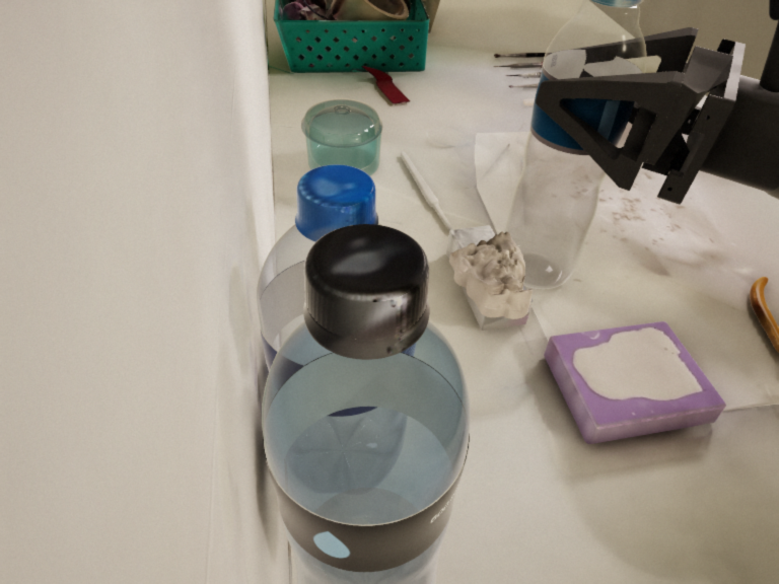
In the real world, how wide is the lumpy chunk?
45 millimeters
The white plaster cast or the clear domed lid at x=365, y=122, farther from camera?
the clear domed lid
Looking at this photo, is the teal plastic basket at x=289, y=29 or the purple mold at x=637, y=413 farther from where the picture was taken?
the teal plastic basket
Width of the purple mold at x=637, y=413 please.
93 millimeters
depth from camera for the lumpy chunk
416 millimeters
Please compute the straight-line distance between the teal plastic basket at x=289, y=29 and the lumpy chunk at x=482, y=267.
448 millimeters
